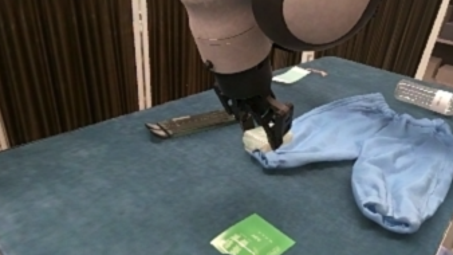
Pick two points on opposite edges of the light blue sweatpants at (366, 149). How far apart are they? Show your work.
Real size ≈ 36.6 cm
Opposite edges: (299, 116), (447, 190)
Apparent size = sqrt((447 - 299)^2 + (190 - 116)^2) = 165 px
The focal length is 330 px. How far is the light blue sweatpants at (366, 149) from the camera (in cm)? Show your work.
Depth = focal length * real size / apparent size = 330 * 36.6 / 165 = 73.2 cm
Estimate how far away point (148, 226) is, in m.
0.500
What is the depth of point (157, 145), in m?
0.701
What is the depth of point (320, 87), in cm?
111.7
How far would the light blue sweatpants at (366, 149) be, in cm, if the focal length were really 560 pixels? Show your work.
Depth = focal length * real size / apparent size = 560 * 36.6 / 165 = 124.2 cm
